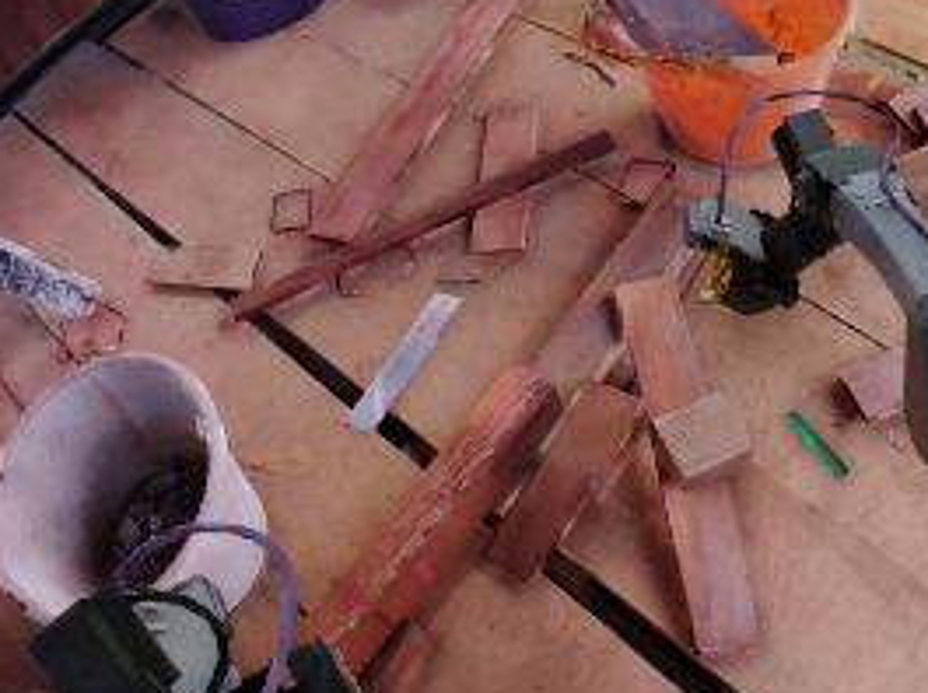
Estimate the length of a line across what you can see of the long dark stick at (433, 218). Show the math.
True span ≈ 52.5 cm
Opposite edges: (231, 311), (612, 137)
Span in the image = √((612 − 231)² + (311 − 137)²) = 419 px
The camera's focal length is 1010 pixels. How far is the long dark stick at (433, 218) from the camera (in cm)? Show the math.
Depth = focal length × true span / span in the image = 1010 × 52.5 / 419 = 126.6 cm
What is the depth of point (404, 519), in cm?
92.8
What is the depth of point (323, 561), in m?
1.062
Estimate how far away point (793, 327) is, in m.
1.022
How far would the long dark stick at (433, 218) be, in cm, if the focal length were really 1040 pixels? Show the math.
Depth = focal length × true span / span in the image = 1040 × 52.5 / 419 = 130.3 cm
